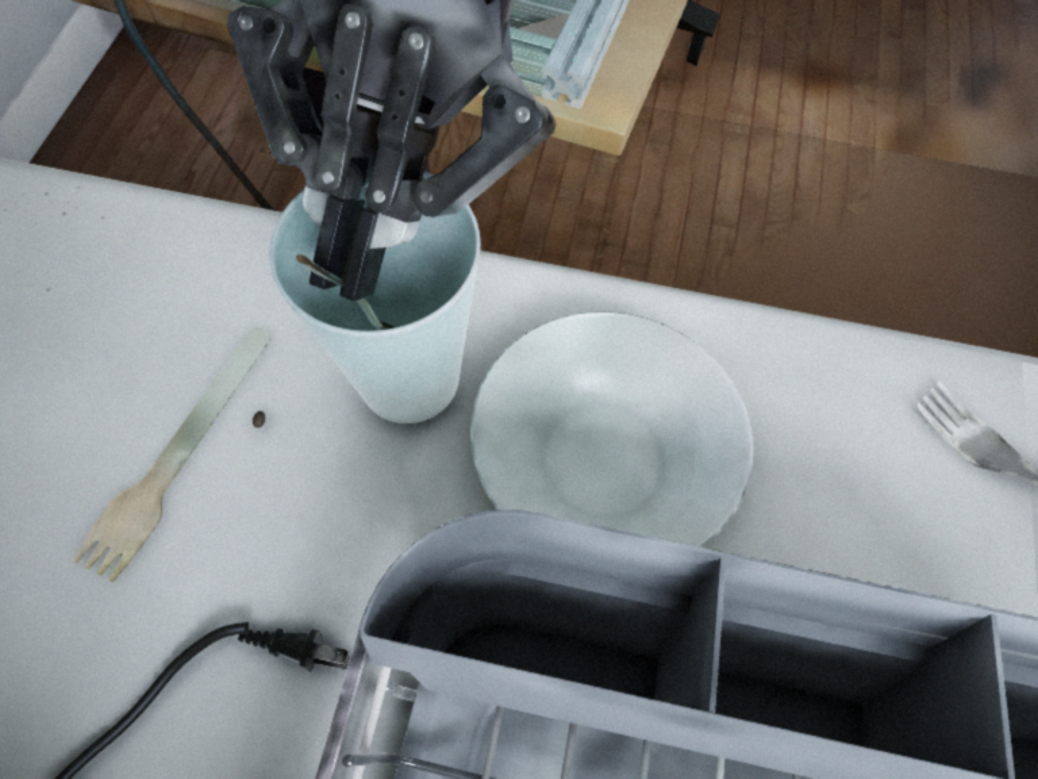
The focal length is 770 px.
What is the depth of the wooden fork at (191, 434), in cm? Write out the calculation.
Physical span ≈ 14.4 cm
Edge pixels: (108, 549), (267, 331)
Span in the image = sqrt((267 - 108)^2 + (549 - 331)^2) = 270 px
Distance from the camera = focal length * physical span / span in the image = 770 * 14.4 / 270 = 41.1 cm
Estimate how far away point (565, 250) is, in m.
1.611
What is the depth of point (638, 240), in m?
1.626
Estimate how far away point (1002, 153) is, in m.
1.748
